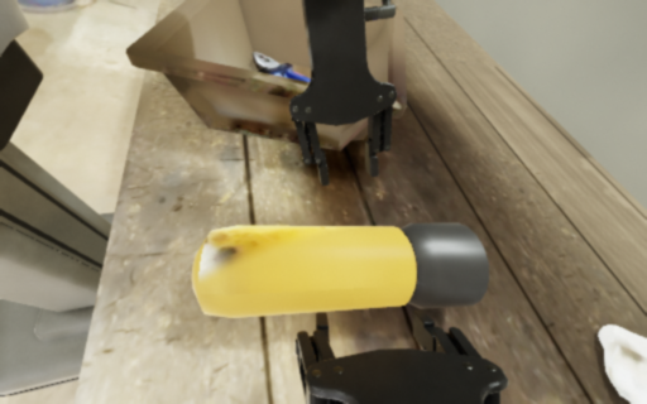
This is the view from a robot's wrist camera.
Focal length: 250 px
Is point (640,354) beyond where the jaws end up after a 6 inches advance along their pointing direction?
no

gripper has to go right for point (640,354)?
yes

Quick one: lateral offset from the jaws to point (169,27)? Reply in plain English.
Roughly 8.8 inches left.

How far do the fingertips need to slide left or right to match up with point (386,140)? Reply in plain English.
1.0 inches right, approximately.

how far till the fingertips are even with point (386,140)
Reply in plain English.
About 1.7 inches.

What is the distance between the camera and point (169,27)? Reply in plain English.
Maybe 12.6 inches.

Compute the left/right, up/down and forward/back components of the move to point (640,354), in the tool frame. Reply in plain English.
You'd move 11.8 inches right, 2.8 inches down and 2.6 inches forward.

